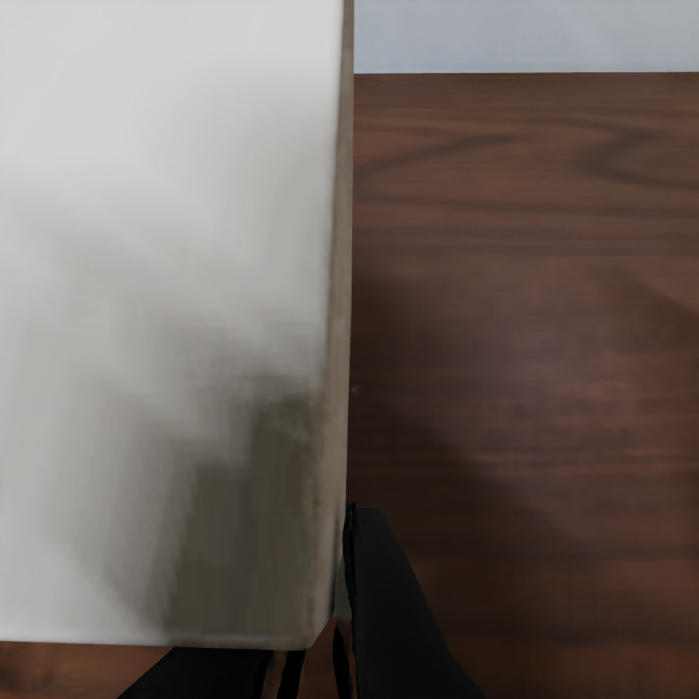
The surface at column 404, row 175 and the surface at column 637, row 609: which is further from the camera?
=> the surface at column 404, row 175
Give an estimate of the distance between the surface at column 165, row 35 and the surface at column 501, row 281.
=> 268 mm
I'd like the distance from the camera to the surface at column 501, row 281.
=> 318 mm
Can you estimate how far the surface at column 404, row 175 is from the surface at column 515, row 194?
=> 56 mm
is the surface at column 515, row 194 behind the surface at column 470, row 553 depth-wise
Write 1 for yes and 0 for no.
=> 1
